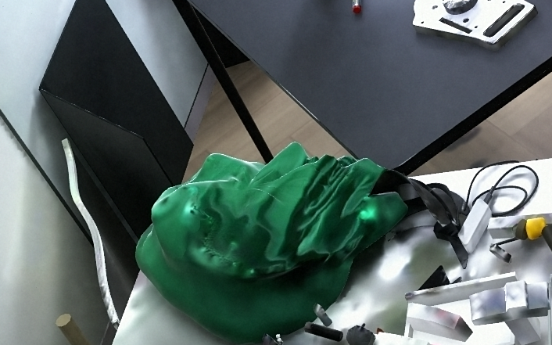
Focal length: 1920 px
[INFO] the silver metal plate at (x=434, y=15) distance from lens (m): 3.93
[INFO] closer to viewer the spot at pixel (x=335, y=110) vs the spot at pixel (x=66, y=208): spot at pixel (x=335, y=110)
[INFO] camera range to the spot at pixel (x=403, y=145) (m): 3.70
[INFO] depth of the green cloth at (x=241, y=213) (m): 3.47
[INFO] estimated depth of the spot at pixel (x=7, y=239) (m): 4.48
